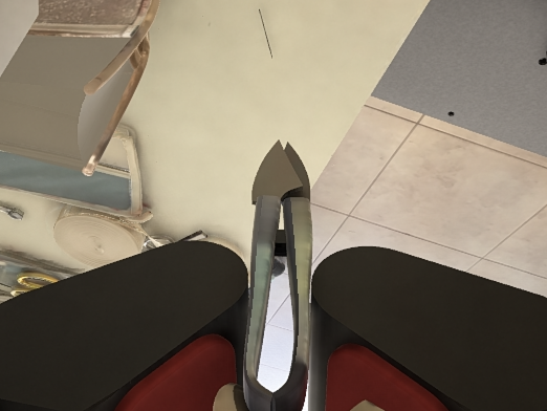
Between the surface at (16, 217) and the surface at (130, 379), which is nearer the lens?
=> Closer: the surface at (130, 379)
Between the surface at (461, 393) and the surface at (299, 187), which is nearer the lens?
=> Closer: the surface at (461, 393)
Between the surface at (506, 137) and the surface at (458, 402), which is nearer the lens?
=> Closer: the surface at (458, 402)
